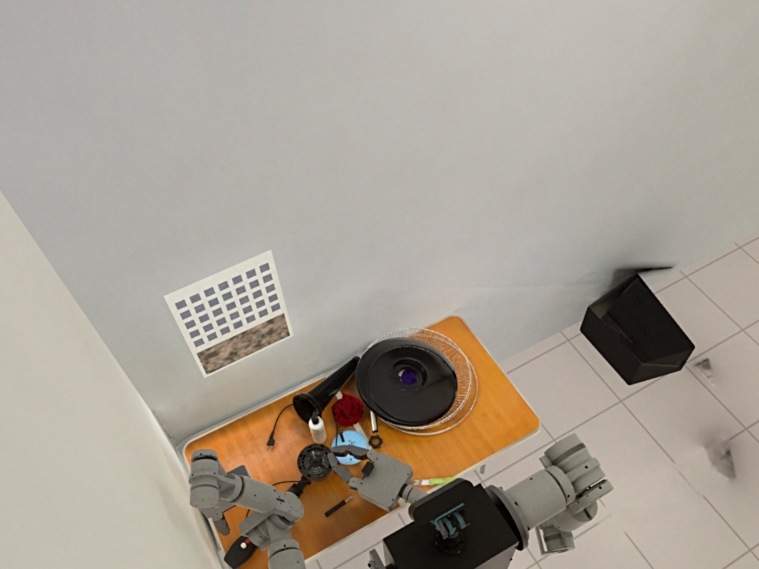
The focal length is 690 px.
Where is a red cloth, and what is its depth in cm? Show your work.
Pixel: (353, 405)
Edge pixels: (338, 422), (357, 398)
Apparent size = √((357 − 338)² + (422 − 398)²) = 31 px
Real size ≈ 11.8 cm
Depth = focal length × real size / apparent size = 690 × 11.8 / 31 = 262.6 cm
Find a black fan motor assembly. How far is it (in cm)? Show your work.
Pixel: (315, 471)
Edge pixels: (315, 443), (315, 482)
Apparent size = 482 − 443 = 39 px
Real size ≈ 13.0 cm
Depth = focal length × real size / apparent size = 690 × 13.0 / 39 = 230.0 cm
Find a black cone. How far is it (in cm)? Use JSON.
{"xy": [305, 401], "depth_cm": 254.5}
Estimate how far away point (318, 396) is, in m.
2.49
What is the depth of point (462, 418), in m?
2.51
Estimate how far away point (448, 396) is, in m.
2.50
